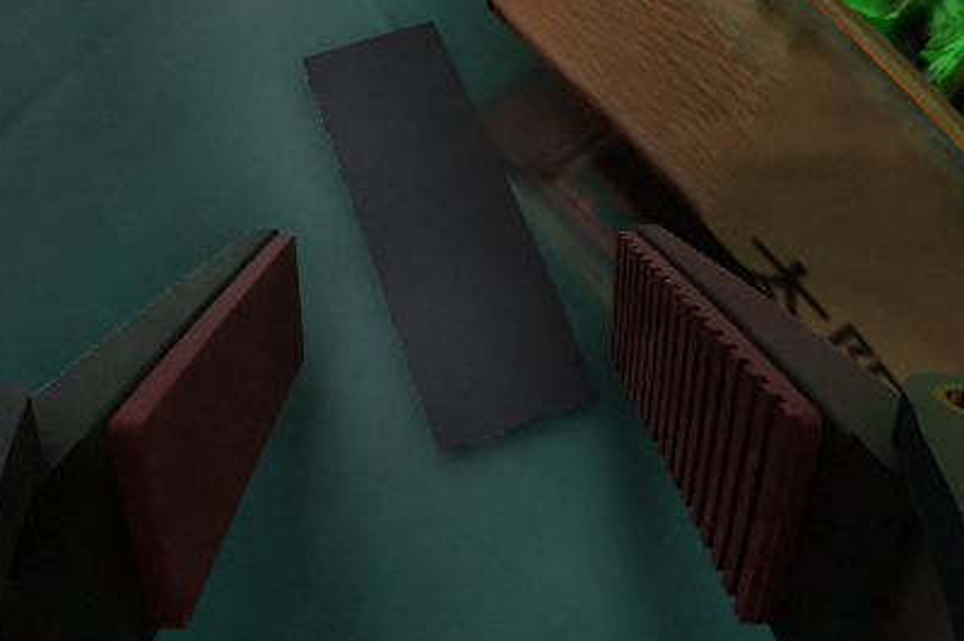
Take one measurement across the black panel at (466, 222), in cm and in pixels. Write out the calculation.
Physical size: about 3.1 cm
Endpoints: (371, 256), (519, 204)
Size in the image = sqrt((519 - 371)^2 + (256 - 204)^2) = 157 px
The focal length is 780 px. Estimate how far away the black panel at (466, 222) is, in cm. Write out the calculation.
Distance from the camera = focal length * physical size / size in the image = 780 * 3.1 / 157 = 15.4 cm
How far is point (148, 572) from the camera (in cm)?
6.4
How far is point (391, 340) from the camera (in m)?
0.148
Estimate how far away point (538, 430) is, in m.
0.142
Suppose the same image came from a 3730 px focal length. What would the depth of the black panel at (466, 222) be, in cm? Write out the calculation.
Distance from the camera = focal length * physical size / size in the image = 3730 * 3.1 / 157 = 73.6 cm
